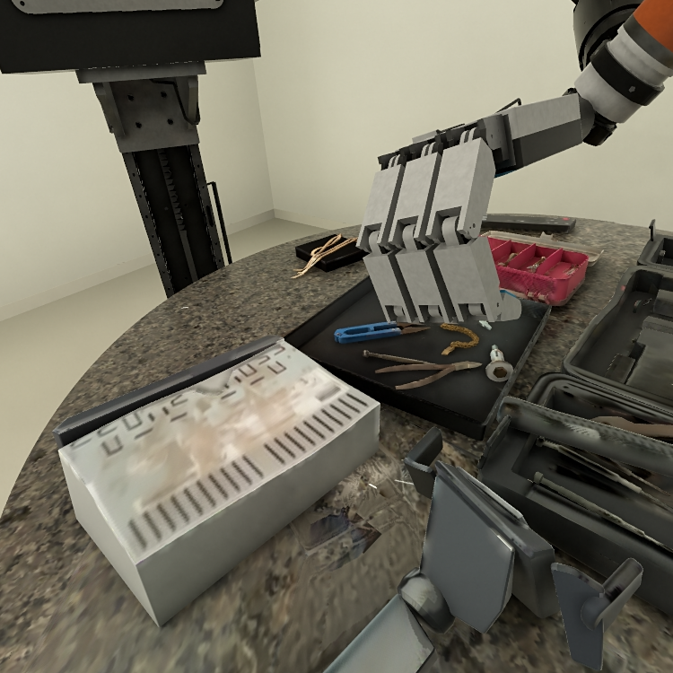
Depth of the thread snips at (343,336) from the viewer?
About 18.5 in
Depth of the black phone mount at (467,533) from the viewer?
About 7.9 in
Depth of the black remote control at (514,222) from the viewer?
About 28.9 in
Depth of the silver car radio at (188,451) from the viewer?
About 11.2 in
Depth of the anchor bolt at (493,371) from the viewer?
About 15.7 in
